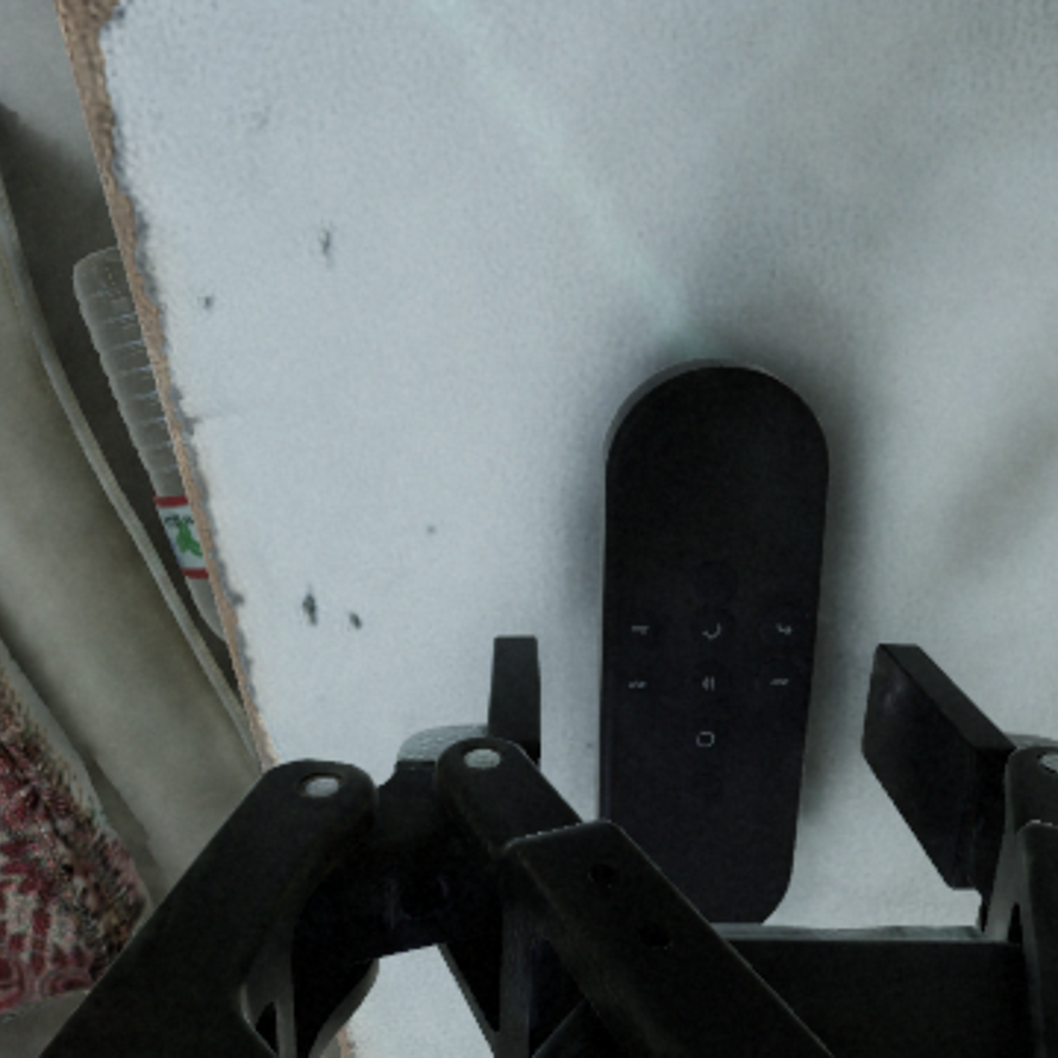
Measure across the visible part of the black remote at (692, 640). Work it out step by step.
Real size: about 3.7 cm
Endpoints: (596, 639), (816, 643)
Size in pixels = sqrt((816 - 596)^2 + (643 - 639)^2) = 220 px
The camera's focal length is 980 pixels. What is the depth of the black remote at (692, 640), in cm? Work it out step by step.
Distance from the camera = focal length * real size / size in pixels = 980 * 3.7 / 220 = 16.5 cm
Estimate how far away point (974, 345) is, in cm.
16.4
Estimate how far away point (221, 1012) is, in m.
0.08
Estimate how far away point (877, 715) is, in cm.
16.3
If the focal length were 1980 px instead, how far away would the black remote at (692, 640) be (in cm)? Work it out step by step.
Distance from the camera = focal length * real size / size in pixels = 1980 * 3.7 / 220 = 33.3 cm
